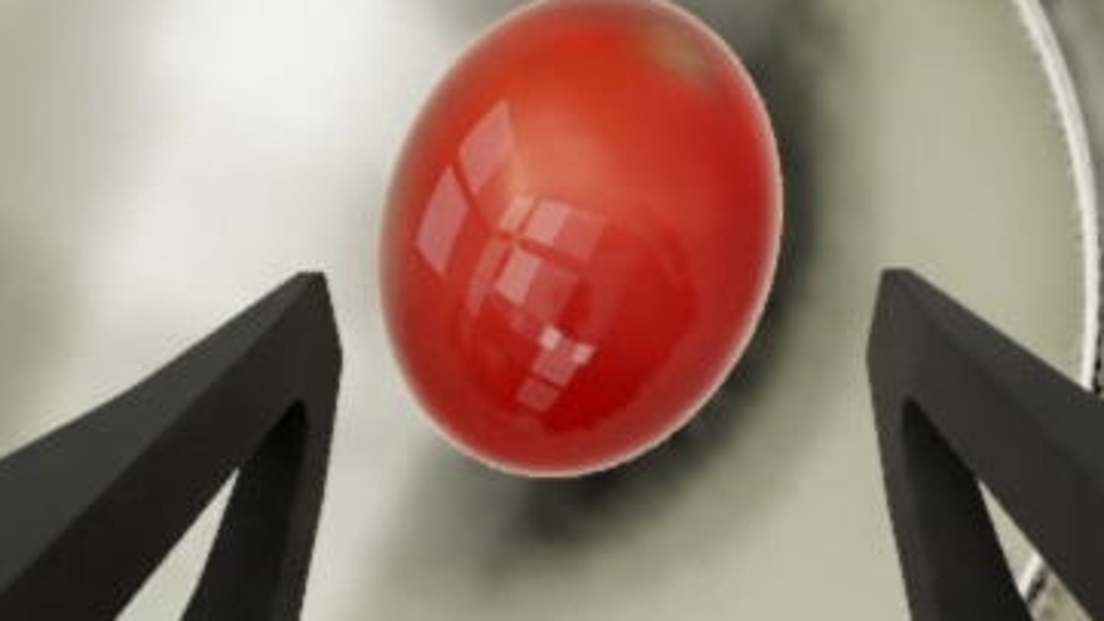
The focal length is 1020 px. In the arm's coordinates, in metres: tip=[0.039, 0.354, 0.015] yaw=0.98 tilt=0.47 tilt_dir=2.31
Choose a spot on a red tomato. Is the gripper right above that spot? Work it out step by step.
Red tomato: pixel (536, 230)
Spot straight below the gripper: (593, 292)
Error right in the picture ≈ -0.006 m
Error up in the picture ≈ 0.008 m
Picture right, in the arm's axes = (cos(yaw), sin(yaw)) = (cos(0.98), sin(0.98)) = (0.557, 0.830)
Picture up, in the arm's axes = (-sin(yaw), cos(yaw)) = (-0.830, 0.557)
Move = error right × picture right + error up × picture up = -0.006 × (0.557, 0.830) + 0.008 × (-0.830, 0.557) = (-0.010, -0.001) m
New position = tip + move = (0.039, 0.354) + (-0.010, -0.001) = (0.029, 0.353) m
Length of the move = √((-0.010)² + (-0.001)²) = 0.010 m
Lined up (within 0.02 m)? 0.010 < 0.02, so yes
